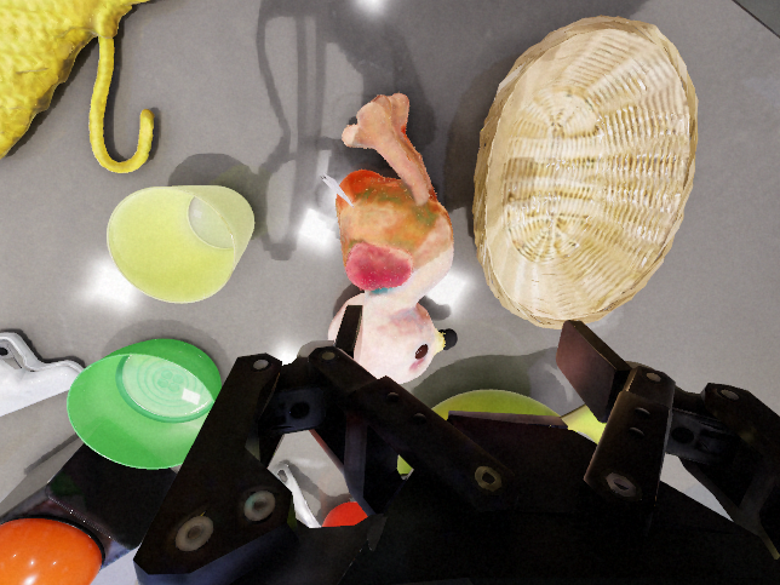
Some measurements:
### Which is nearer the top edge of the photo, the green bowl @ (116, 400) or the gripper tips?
the gripper tips

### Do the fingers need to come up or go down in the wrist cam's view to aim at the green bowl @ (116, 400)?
down

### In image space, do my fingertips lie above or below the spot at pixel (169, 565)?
above

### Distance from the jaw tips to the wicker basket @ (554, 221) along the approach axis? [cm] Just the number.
17.1

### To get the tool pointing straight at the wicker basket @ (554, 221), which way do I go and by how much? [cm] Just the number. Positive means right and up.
(11.4, 0.8)

